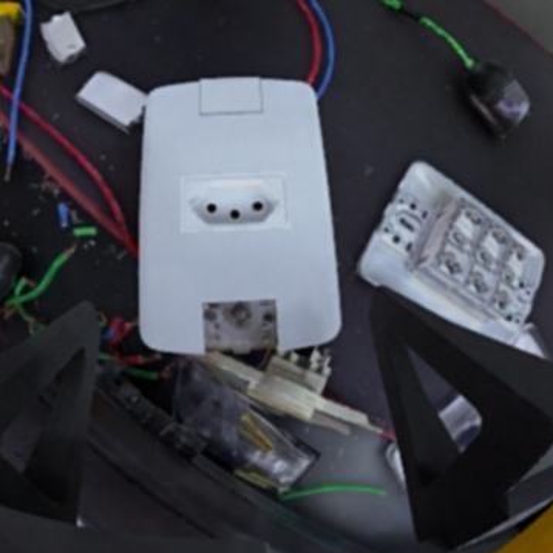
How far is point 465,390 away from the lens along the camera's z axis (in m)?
0.071

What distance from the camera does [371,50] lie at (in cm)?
21.6

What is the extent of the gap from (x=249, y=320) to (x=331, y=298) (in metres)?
0.032

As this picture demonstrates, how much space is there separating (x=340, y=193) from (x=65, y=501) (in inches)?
7.42

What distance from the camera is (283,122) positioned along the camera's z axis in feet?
0.486

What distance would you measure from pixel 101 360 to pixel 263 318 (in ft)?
0.334

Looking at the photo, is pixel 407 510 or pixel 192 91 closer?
pixel 192 91

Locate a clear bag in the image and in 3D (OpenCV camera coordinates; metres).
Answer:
(223, 434), at (-0.025, 0.082, 0.180)

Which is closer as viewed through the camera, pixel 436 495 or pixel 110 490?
pixel 436 495

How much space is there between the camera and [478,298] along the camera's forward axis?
0.178 metres

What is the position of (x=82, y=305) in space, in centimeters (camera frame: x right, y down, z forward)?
(-5.8, 1.1, 10.4)

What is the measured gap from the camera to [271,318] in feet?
0.474

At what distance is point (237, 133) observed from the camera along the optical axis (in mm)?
146

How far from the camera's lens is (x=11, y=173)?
0.188m

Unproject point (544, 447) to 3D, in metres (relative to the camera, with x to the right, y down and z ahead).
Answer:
(0.043, 0.030, 0.047)

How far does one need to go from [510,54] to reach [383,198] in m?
0.190

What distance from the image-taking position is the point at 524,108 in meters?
0.185

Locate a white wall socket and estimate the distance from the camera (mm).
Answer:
[224, 263], 140 mm

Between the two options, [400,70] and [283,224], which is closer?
[283,224]
